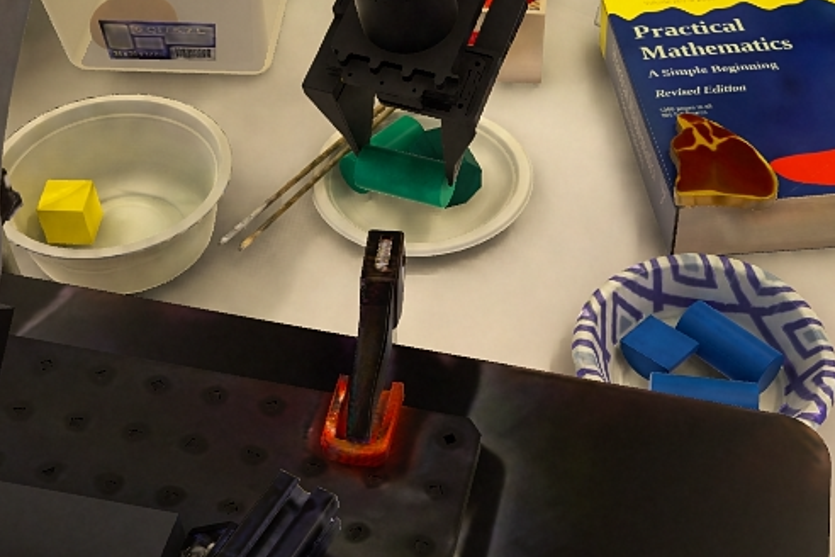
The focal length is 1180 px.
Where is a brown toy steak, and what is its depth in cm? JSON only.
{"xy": [735, 162], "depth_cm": 75.6}
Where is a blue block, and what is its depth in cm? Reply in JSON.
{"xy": [723, 343], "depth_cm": 68.5}
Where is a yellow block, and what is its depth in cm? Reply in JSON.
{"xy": [73, 208], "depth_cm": 74.6}
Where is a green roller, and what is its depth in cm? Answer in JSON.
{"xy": [413, 184], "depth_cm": 74.2}
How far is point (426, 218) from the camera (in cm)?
79.3
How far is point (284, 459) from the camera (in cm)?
47.4
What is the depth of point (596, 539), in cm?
46.6
